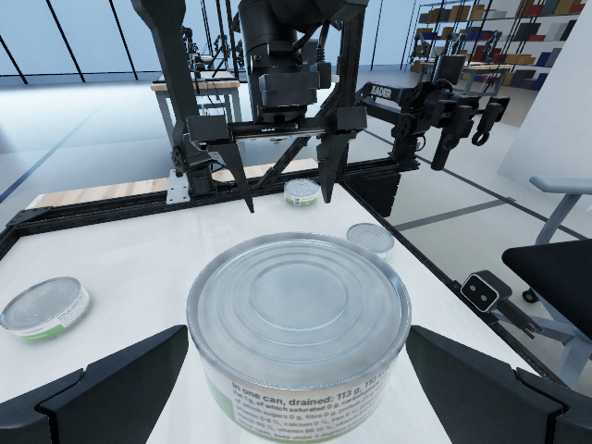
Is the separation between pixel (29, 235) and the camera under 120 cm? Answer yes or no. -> yes
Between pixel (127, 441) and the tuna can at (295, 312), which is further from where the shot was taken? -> the tuna can at (295, 312)
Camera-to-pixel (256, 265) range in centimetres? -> 11.8 cm
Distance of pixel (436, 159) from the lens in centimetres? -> 65.0 cm
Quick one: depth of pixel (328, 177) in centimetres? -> 27.2 cm
